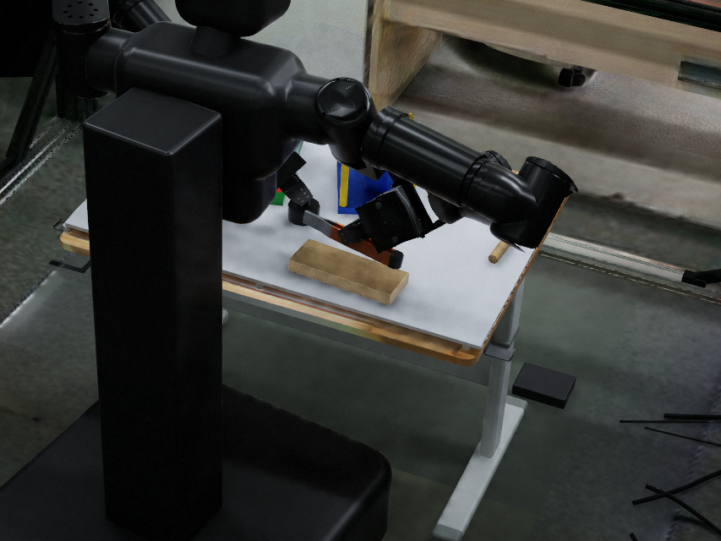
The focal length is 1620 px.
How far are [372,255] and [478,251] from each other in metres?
0.240

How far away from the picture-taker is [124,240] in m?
2.424

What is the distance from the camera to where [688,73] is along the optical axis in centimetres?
401.2

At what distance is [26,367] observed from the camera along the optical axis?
353.2 cm

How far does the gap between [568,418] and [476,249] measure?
2.289 feet

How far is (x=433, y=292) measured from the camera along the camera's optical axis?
2829 mm

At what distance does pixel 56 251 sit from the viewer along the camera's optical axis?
3.879m

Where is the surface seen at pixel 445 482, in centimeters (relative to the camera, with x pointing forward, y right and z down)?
(331.1, 17.3, 43.3)

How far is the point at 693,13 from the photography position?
354.8 centimetres

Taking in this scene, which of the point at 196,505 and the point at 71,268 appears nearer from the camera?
the point at 196,505

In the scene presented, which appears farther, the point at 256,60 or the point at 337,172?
the point at 337,172

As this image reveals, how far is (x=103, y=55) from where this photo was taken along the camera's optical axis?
249.2 cm

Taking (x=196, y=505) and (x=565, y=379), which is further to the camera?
(x=565, y=379)

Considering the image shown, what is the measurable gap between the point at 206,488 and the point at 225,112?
0.715 metres

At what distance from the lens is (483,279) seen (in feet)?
9.405

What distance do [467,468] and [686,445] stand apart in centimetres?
49.3

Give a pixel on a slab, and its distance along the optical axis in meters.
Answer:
(314,256), 2.854 meters

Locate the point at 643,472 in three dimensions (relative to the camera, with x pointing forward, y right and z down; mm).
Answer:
(3366, 588, 419)
